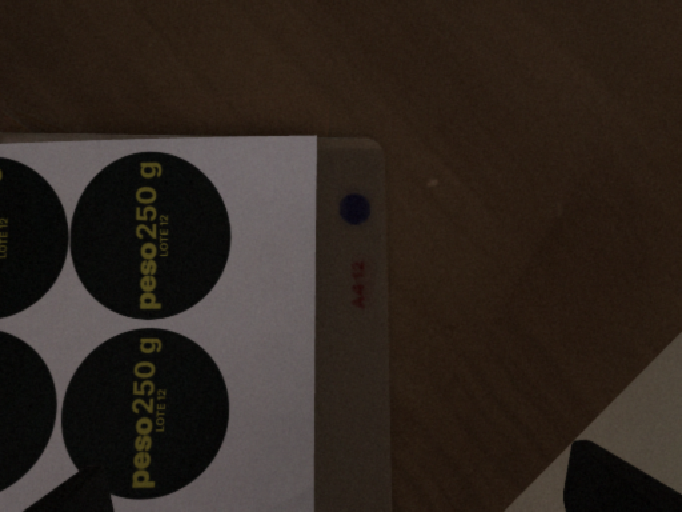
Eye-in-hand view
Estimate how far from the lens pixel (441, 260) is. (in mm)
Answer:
254mm, roughly.
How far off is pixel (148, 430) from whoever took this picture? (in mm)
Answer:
Roughly 230mm.
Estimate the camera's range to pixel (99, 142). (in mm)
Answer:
235mm, roughly.
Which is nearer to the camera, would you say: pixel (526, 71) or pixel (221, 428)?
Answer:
Pixel (221, 428), it seems.
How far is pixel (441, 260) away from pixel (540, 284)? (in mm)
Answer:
41mm or so.
